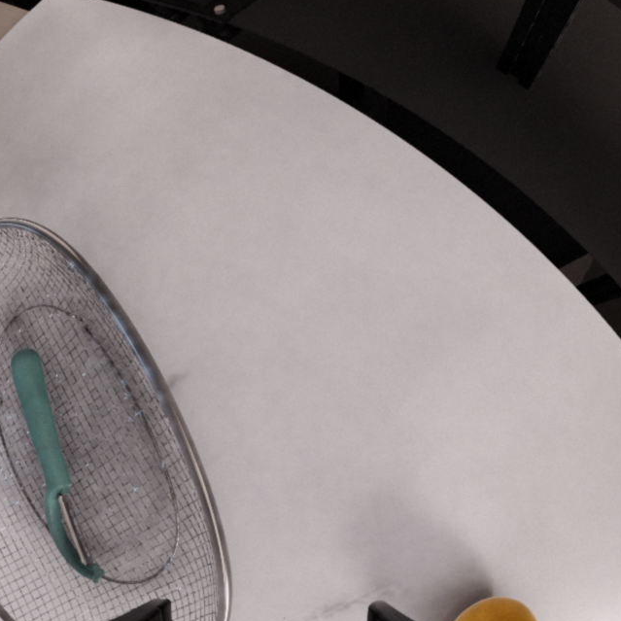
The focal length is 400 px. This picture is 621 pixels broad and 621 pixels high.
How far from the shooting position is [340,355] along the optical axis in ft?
0.752

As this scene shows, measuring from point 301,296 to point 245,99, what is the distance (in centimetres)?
15.7

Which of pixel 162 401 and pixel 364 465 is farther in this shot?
pixel 364 465

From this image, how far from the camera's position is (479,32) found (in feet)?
0.843

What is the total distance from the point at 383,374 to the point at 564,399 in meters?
0.122

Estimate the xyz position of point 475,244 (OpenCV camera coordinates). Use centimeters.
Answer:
(10.4, -4.3, 23.5)

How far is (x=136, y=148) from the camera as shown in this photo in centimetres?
26.5

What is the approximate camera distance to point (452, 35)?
25.7cm

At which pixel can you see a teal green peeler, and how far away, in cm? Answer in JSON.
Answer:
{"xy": [25, 362], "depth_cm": 21.0}

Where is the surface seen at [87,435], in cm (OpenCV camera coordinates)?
(-15.1, 8.3, 23.1)

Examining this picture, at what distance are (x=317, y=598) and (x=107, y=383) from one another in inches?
7.74

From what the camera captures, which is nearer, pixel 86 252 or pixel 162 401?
pixel 162 401

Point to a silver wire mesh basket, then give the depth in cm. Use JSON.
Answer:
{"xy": [195, 476], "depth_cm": 15.6}

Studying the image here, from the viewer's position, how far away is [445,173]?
24.5 cm

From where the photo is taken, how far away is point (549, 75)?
24.7cm

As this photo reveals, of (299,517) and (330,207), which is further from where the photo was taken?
(330,207)

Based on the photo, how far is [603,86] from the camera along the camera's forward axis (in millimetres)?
244

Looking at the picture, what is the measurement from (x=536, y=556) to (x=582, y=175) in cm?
26.3

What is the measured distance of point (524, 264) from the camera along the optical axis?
23.1cm
